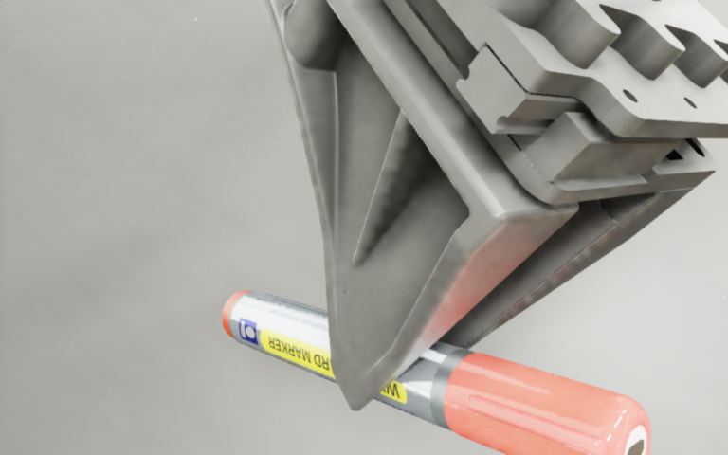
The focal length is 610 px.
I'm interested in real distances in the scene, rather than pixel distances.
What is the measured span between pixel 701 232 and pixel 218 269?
249mm

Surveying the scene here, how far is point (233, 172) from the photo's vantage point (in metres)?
0.321

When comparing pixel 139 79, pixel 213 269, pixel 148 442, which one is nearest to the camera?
pixel 148 442

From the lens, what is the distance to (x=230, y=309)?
0.189 metres

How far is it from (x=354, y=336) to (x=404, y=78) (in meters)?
0.066

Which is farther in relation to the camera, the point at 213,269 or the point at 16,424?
the point at 213,269

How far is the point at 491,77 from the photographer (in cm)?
7.4

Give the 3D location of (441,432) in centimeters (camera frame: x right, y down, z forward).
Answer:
(3.1, 8.2, 24.2)

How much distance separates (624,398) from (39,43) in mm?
392

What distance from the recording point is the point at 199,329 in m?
0.262

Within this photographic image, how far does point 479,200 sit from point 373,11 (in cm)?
3.9

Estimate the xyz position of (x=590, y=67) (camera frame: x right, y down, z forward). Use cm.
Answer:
(2.9, -2.0, 7.8)

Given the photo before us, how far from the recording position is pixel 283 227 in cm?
30.0

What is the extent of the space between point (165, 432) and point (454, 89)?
0.195 meters

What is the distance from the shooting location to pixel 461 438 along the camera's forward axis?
0.791ft

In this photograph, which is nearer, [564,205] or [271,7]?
[564,205]

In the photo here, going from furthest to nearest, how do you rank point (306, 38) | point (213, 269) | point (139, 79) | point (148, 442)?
point (139, 79) → point (213, 269) → point (148, 442) → point (306, 38)

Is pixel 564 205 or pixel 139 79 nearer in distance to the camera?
pixel 564 205

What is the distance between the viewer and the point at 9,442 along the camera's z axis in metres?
0.226

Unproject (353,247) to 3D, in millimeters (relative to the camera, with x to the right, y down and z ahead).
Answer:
(-2, 4, 133)

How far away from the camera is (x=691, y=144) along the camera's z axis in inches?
4.78

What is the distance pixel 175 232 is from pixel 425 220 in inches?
8.09

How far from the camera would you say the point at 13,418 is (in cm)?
23.2
